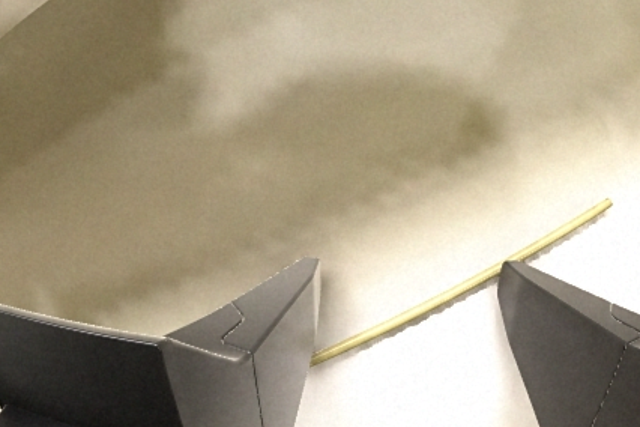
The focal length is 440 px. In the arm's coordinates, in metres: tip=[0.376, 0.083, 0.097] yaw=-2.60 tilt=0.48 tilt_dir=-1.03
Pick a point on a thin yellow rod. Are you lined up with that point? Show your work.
Thin yellow rod: pixel (540, 242)
Spot straight below the gripper: (409, 280)
Offset right in the picture ≈ 0.035 m
Offset up in the picture ≈ 0.010 m
Picture right, in the arm's axes = (cos(yaw), sin(yaw)) = (cos(-2.60), sin(-2.60)) = (-0.857, -0.516)
Picture up, in the arm's axes = (-sin(yaw), cos(yaw)) = (0.516, -0.857)
Move = offset right * picture right + offset up * picture up = 0.035 * (-0.857, -0.516) + 0.010 * (0.516, -0.857) = (-0.025, -0.027) m
Goal = tip + move = (0.376, 0.083) + (-0.025, -0.027) = (0.351, 0.056) m
Length of the move = sqrt((-0.025)^2 + (-0.027)^2) = 0.037 m
Lined up (within 0.02 m)? 0.037 >= 0.02, so no
